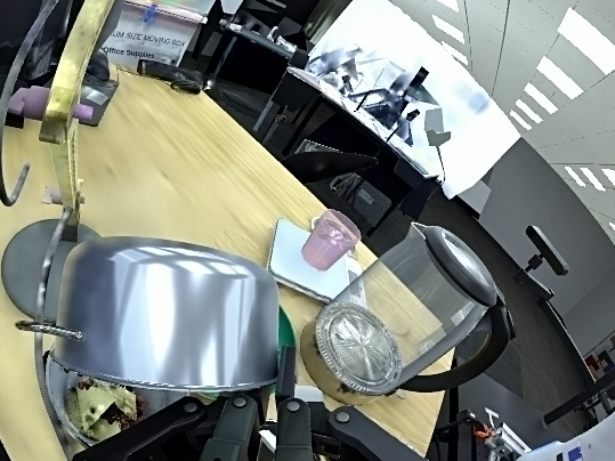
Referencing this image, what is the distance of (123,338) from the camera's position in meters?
0.084

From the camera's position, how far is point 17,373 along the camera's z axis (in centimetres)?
16.8

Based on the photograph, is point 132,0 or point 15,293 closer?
point 15,293

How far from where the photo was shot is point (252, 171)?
69.7 centimetres

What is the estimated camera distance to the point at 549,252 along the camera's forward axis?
60.3cm

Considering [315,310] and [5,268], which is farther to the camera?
[315,310]

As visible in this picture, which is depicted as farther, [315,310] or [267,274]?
[315,310]

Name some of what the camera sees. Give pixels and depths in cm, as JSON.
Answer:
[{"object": "pale yellow chunk", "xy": [126, 404], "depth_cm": 20.5}, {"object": "pink translucent cup", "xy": [323, 248], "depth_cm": 48.0}, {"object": "desk lamp", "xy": [39, 102], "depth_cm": 10.2}, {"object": "kettle", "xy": [450, 292], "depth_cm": 27.4}, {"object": "silver metal pot", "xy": [207, 342], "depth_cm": 9.6}]

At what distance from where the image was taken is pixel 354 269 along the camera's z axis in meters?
0.596

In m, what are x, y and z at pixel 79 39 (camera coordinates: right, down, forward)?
(-0.115, -0.095, 0.101)

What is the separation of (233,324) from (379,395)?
13.13 inches

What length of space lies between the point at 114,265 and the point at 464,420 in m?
0.621

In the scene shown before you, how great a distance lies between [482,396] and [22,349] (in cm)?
83.9

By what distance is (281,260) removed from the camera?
1.566ft

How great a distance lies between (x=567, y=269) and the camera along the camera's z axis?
1.825 ft

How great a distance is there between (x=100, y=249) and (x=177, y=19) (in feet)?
3.752

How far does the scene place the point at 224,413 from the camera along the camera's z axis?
9.5cm

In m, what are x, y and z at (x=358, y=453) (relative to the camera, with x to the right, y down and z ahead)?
(0.020, 0.088, 0.097)
